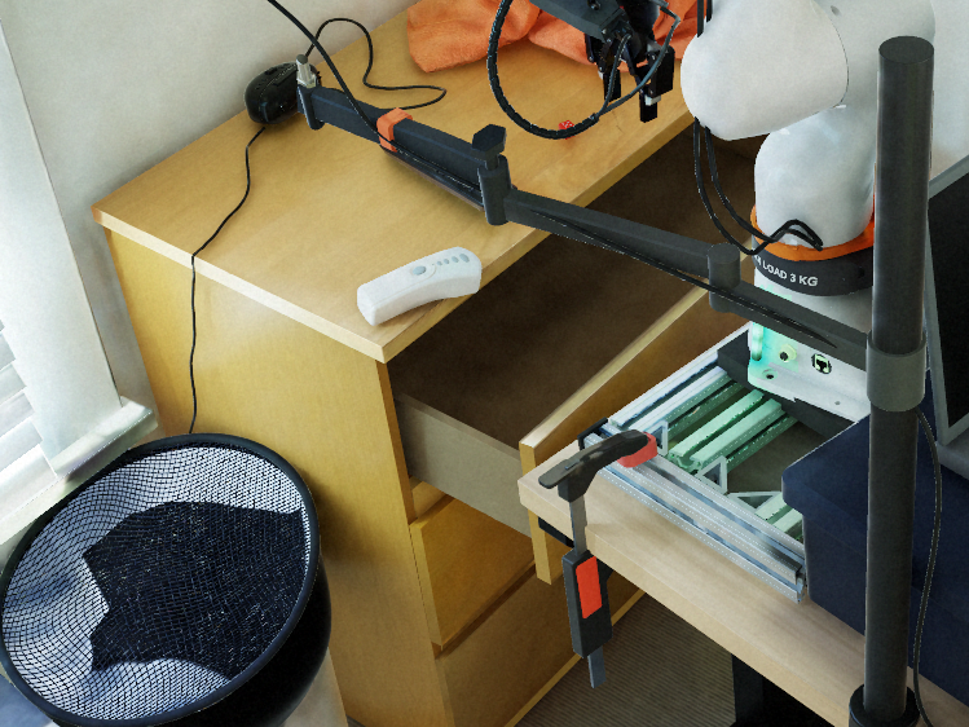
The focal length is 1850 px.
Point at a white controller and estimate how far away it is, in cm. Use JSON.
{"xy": [453, 269], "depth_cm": 198.5}
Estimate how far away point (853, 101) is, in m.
1.660
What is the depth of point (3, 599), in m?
2.185
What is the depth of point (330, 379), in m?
2.055
